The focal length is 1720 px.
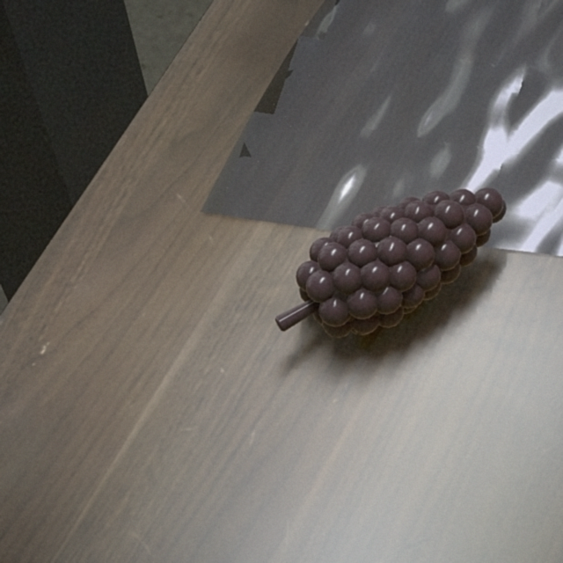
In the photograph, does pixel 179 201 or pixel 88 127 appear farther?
pixel 88 127

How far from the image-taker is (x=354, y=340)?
974 mm

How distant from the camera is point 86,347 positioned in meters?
0.99

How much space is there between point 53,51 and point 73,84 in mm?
58

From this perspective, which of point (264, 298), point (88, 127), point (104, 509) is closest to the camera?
point (104, 509)

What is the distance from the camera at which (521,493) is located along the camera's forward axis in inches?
36.04

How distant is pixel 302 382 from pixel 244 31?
0.26 meters

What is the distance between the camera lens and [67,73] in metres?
1.46

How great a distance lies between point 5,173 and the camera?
5.163 ft

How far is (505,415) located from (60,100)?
2.146 feet

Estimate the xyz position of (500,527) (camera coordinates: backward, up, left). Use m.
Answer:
(-0.907, -0.130, -0.116)

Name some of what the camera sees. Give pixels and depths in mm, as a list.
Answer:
- toy grapes [430, 249]: 935 mm

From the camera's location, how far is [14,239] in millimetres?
1687

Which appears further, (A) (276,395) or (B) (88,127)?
(B) (88,127)

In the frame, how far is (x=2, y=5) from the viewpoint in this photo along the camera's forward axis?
1.33m

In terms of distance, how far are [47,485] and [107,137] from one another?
682mm

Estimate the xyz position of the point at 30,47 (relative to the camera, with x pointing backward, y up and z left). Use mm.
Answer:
(-1390, 189, 203)

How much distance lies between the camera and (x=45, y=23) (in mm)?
1398
